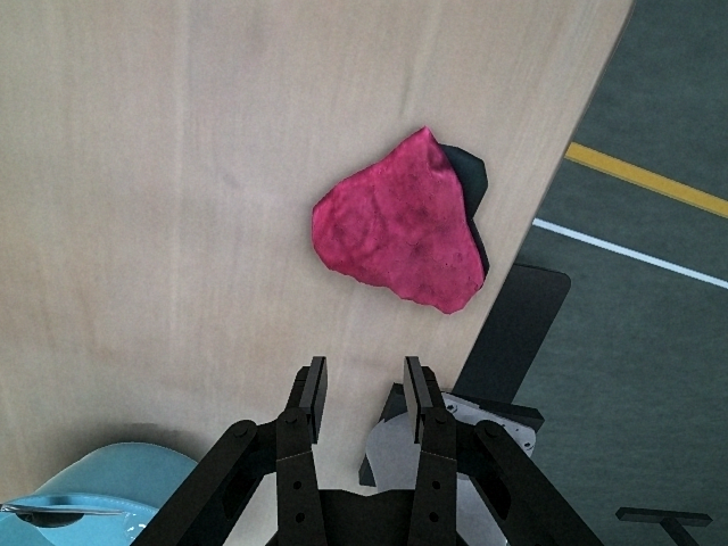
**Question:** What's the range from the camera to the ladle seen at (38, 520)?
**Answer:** 10.3 inches.

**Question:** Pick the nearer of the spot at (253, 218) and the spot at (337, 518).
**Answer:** The spot at (337, 518).

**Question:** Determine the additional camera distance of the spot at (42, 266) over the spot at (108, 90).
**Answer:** 2.1 inches.

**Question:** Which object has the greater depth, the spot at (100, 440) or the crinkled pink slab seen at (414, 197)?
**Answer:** The spot at (100, 440).

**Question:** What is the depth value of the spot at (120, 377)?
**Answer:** 13.7 inches.

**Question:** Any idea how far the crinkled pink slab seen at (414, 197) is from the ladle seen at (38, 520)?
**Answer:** 17.4 inches.

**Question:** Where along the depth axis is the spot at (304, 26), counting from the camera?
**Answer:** 9.0 inches.

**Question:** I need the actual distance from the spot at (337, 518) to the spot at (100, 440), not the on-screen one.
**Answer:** 18.6 inches.

